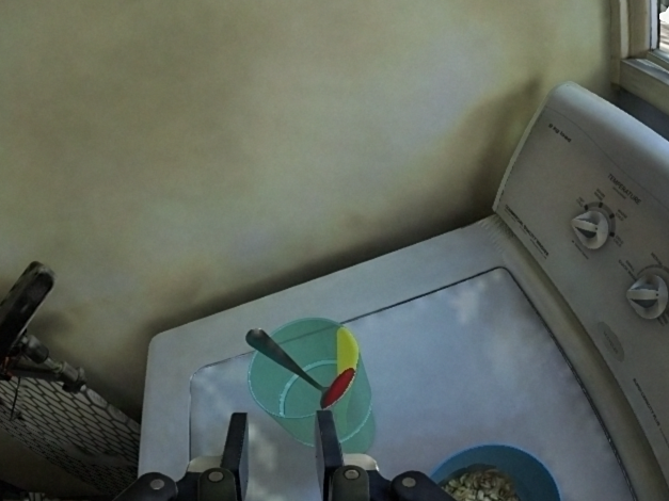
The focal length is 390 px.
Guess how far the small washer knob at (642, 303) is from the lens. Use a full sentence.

From the viewpoint of this photo, the small washer knob at (642, 303) is 9.0 inches away.

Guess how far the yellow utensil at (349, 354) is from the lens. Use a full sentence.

From the viewpoint of this photo, the yellow utensil at (349, 354) is 9.6 inches away.

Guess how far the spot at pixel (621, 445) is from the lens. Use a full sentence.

From the viewpoint of this photo, the spot at pixel (621, 445) is 9.4 inches away.

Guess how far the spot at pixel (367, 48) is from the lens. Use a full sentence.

From the viewpoint of this photo, the spot at pixel (367, 48) is 14.6 inches away.

